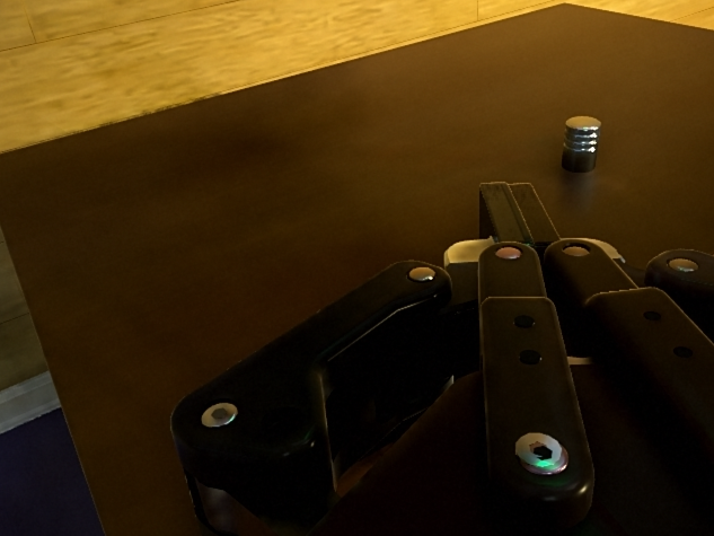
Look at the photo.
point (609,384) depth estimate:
3.7 inches
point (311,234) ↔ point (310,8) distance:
40.2 inches
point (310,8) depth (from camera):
43.8 inches
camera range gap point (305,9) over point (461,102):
32.7 inches
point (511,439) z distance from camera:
3.0 inches
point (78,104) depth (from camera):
38.4 inches
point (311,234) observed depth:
7.7 inches
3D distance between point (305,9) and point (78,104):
16.2 inches
